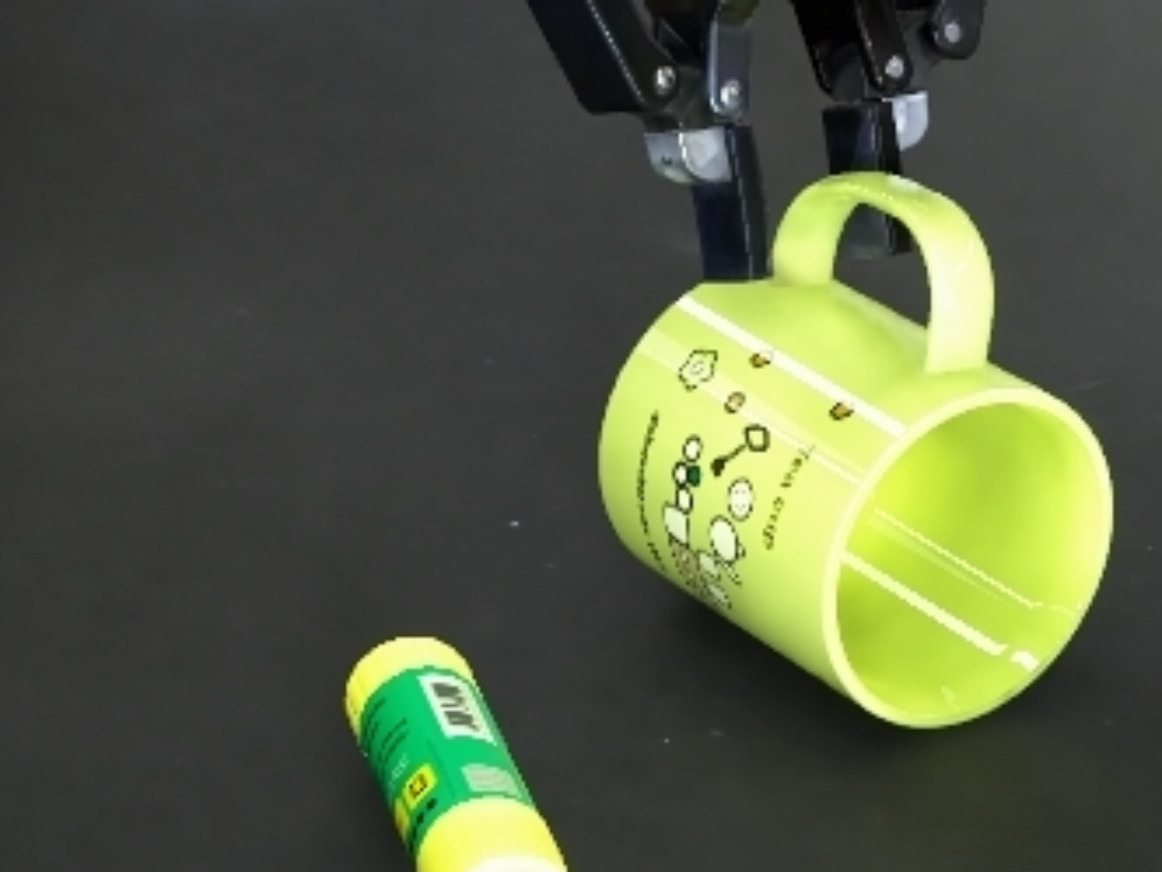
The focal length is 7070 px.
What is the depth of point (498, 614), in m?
1.72
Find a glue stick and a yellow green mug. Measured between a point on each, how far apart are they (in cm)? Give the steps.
Glue stick: pixel (404, 681), depth ≈ 161.4 cm
Yellow green mug: pixel (799, 530), depth ≈ 164.7 cm
Offset in the image plane ≈ 9.5 cm
Depth offset = 164.7 - 161.4 = 3.3 cm
Distance = √(offset in the image plane² + depth offset²) = √(9.5² + 3.3²) = 10.1 cm
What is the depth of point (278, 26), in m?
2.05
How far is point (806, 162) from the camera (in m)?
2.00
